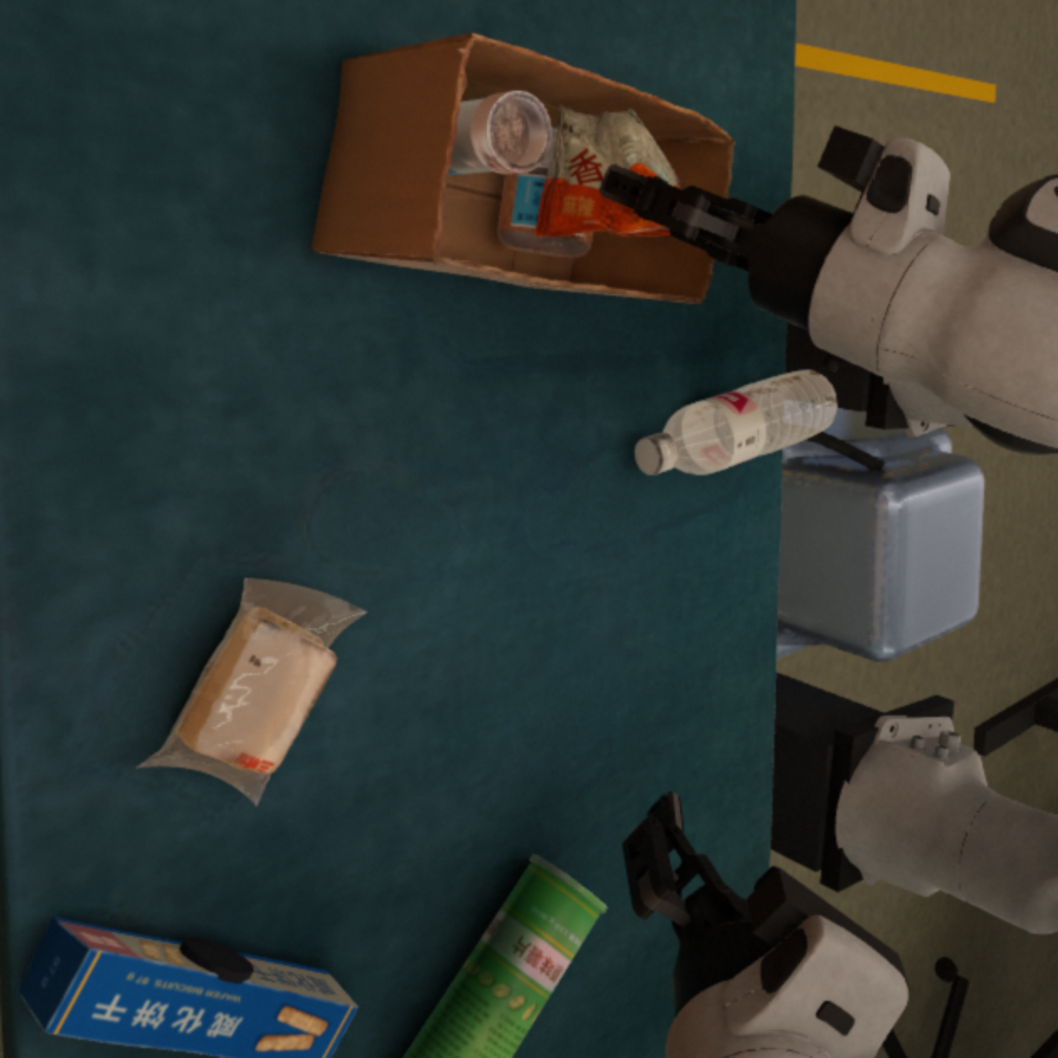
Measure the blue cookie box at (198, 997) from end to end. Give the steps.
Actual size ≈ 21.2 cm
Opposite edges: (28, 970), (350, 1022)
Size in pixels = √((350 − 28)² + (1022 − 970)²) = 326 px
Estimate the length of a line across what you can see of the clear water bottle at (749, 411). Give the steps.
Actual size ≈ 6.2 cm
Opposite edges: (741, 387), (763, 454)
Size in pixels = √((763 − 741)² + (454 − 387)²) = 71 px
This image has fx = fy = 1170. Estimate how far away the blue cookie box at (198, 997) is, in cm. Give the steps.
Distance from the camera = focal length × actual size / size in pixels = 1170 × 21.2 / 326 = 76.1 cm
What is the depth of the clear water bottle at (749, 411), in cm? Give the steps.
Distance from the camera = focal length × actual size / size in pixels = 1170 × 6.2 / 71 = 102.2 cm
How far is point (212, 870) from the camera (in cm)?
76.4
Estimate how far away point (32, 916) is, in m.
0.686
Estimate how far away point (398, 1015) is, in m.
0.884
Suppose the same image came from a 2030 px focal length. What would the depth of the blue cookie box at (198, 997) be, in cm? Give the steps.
Distance from the camera = focal length × actual size / size in pixels = 2030 × 21.2 / 326 = 132.0 cm
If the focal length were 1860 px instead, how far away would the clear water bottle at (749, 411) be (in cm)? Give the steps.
Distance from the camera = focal length × actual size / size in pixels = 1860 × 6.2 / 71 = 162.4 cm
